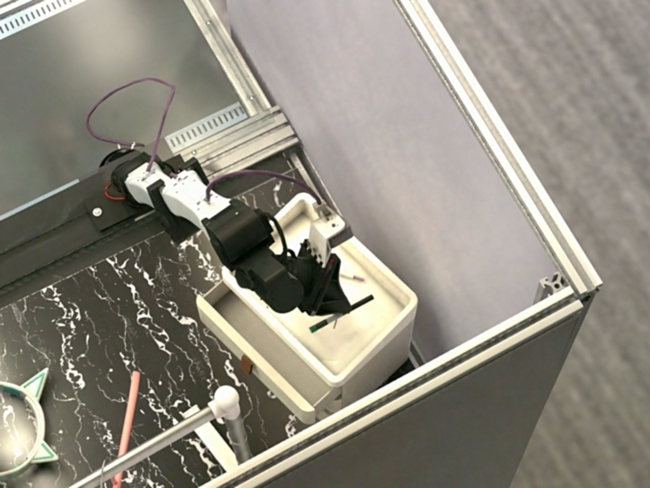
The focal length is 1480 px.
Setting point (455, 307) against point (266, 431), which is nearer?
point (455, 307)

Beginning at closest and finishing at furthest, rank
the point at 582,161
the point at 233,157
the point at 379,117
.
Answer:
the point at 379,117 < the point at 233,157 < the point at 582,161

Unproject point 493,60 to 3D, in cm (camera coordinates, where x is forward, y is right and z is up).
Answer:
(371.9, 42.3, 46.2)

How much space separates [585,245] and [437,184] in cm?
156.1

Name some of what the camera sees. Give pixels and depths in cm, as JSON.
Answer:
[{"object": "clothes rack", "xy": [195, 422], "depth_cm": 199.9}, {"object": "empty pink hanger", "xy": [128, 419], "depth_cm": 210.6}]

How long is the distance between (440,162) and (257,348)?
2.051 feet

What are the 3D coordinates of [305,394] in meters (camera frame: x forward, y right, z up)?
(2.437, -0.031, -0.248)

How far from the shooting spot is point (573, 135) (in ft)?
11.93

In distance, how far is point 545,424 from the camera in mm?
3357

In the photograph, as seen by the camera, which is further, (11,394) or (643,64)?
(643,64)

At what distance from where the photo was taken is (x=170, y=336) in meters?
2.64

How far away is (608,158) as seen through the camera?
361.1 centimetres

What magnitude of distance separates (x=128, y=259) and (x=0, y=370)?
303mm

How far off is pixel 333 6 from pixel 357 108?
20.3 centimetres

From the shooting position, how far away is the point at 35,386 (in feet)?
8.46

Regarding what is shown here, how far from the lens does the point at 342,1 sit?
2.07 m

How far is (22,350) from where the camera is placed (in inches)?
103.74

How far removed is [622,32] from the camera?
3.75 metres
